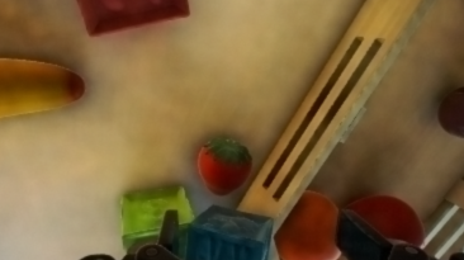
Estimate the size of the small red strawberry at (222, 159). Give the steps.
Real size ~ 4.5 cm
Endpoints: (212, 139), (237, 188)
Size in pixels = sqrt((237 - 212)**2 + (188 - 139)**2) = 55 px
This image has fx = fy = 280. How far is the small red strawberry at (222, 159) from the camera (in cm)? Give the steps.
Depth = focal length * real size / size in pixels = 280 * 4.5 / 55 = 22.9 cm
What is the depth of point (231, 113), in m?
0.245
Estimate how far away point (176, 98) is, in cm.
22.7
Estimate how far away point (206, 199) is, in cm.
27.7
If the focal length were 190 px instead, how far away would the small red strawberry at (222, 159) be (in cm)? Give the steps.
Depth = focal length * real size / size in pixels = 190 * 4.5 / 55 = 15.5 cm
